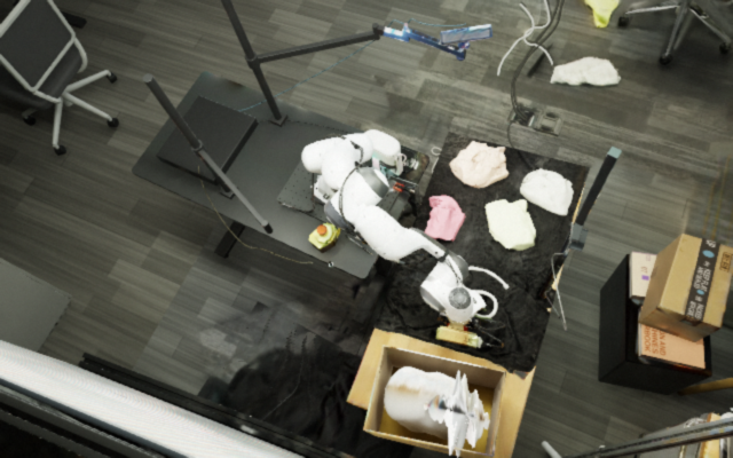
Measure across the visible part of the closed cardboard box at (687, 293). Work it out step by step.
True size ≈ 40.7 cm
Edge pixels: (676, 336), (703, 238)
Size in the image = √((703 − 676)² + (336 − 238)²) = 102 px
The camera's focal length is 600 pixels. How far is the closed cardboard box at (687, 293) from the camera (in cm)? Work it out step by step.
Distance = focal length × true size ÷ size in the image = 600 × 40.7 ÷ 102 = 239.4 cm
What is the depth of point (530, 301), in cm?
222.3
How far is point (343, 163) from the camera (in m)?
1.840
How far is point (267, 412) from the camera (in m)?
3.061
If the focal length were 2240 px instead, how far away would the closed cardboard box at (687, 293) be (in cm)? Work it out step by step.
Distance = focal length × true size ÷ size in the image = 2240 × 40.7 ÷ 102 = 893.8 cm
